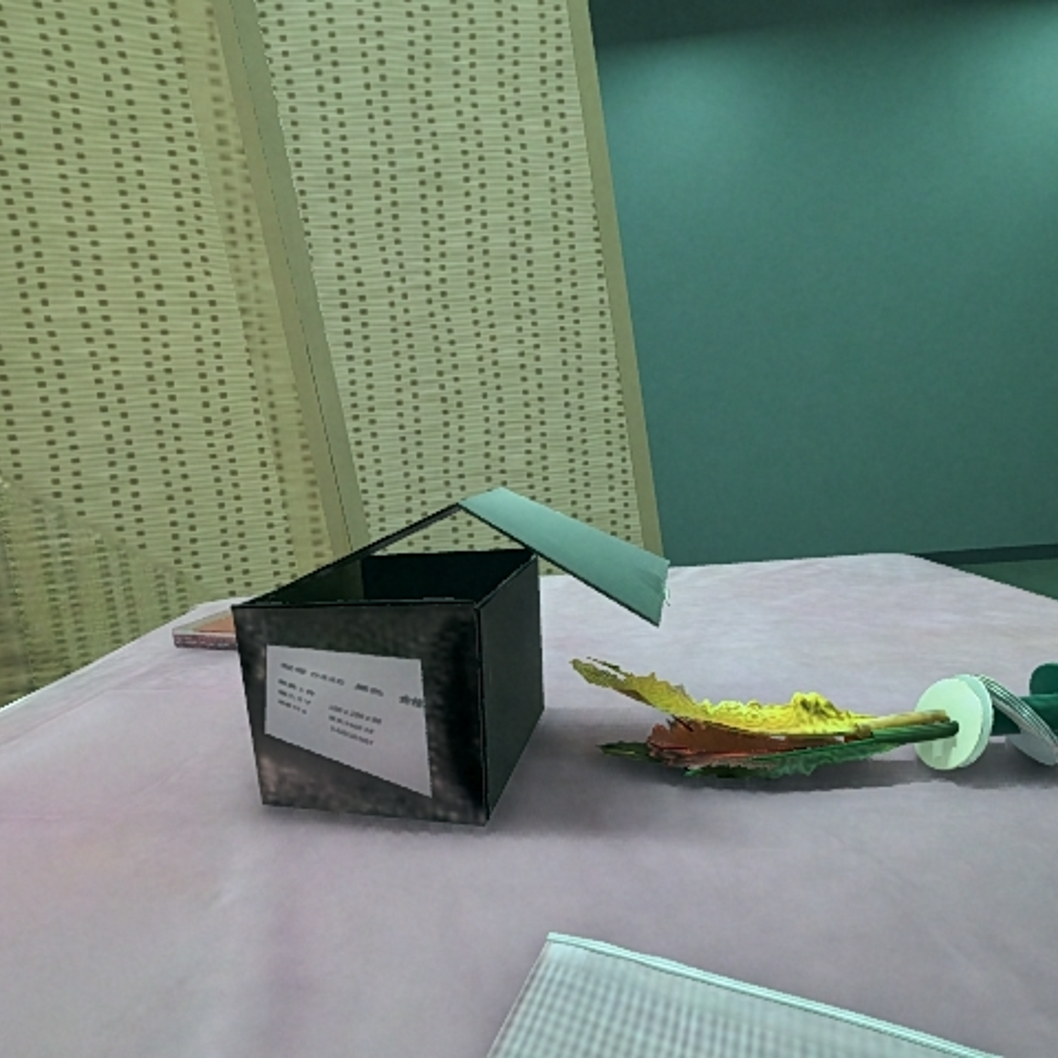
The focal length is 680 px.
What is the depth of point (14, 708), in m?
0.431
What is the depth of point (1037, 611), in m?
0.450
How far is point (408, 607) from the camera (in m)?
0.252
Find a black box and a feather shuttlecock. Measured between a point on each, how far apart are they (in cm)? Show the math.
Black box: pixel (406, 691), depth: about 25.3 cm
Feather shuttlecock: pixel (979, 704), depth: about 25.5 cm
Difference in the image plane: about 21.5 cm
Depth difference = 25.5 - 25.3 = 0.2 cm
Total distance = sqrt(difference in the image plane^2 + depth difference^2) = sqrt(21.5^2 + 0.2^2) = 21.5 cm
